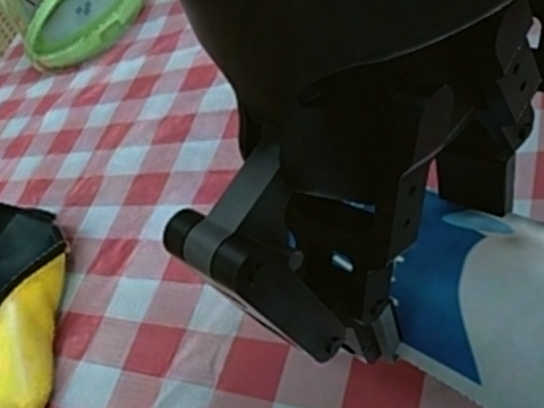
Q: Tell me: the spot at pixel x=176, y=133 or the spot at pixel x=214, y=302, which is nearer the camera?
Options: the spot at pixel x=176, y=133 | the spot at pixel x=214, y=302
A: the spot at pixel x=214, y=302
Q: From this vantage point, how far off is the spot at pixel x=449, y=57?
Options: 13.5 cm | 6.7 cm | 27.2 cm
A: 13.5 cm
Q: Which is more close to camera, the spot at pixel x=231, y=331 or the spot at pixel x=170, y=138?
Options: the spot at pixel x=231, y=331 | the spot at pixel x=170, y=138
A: the spot at pixel x=231, y=331
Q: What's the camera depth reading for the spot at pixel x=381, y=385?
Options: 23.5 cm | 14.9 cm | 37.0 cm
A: 23.5 cm
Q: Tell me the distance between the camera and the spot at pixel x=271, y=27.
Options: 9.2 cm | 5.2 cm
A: 9.2 cm
